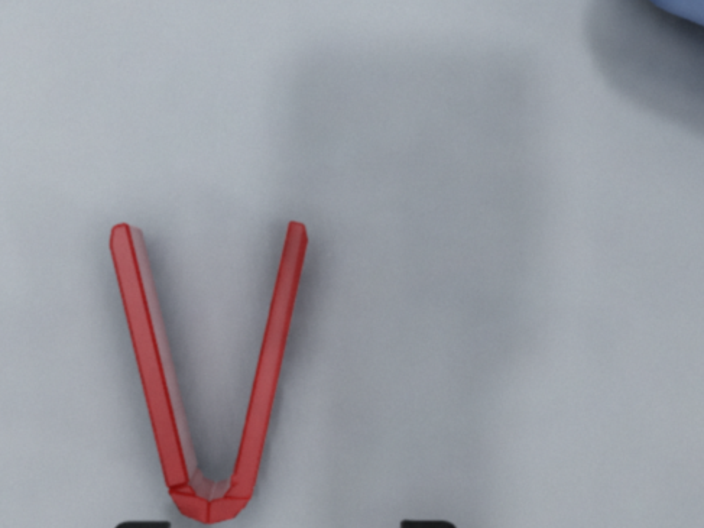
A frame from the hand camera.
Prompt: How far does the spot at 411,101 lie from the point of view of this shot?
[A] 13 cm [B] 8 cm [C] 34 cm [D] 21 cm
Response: [D] 21 cm

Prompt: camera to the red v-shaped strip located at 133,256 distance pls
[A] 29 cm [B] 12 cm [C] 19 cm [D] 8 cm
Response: [C] 19 cm

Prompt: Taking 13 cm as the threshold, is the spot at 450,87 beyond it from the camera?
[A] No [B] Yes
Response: [B] Yes

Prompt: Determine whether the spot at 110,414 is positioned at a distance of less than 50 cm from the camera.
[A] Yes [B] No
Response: [A] Yes

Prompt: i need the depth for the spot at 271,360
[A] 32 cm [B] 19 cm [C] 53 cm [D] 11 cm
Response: [B] 19 cm

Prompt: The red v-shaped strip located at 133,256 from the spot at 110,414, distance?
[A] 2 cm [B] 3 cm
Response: [B] 3 cm

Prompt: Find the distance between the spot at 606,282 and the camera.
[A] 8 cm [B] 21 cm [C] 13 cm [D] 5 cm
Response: [B] 21 cm

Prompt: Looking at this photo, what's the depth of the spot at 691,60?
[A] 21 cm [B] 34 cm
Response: [A] 21 cm

